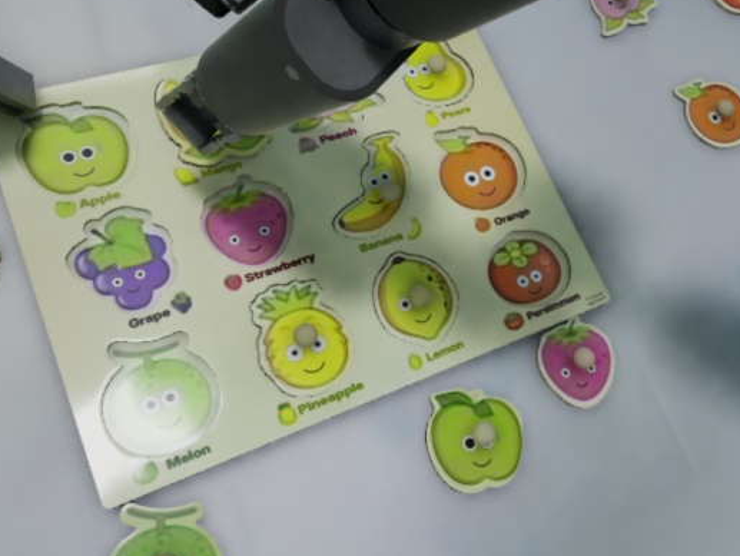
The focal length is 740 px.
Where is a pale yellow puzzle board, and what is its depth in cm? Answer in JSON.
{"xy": [169, 328], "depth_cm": 37.5}
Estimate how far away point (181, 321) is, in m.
0.378
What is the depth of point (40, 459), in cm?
34.4
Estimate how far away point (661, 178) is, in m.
0.501
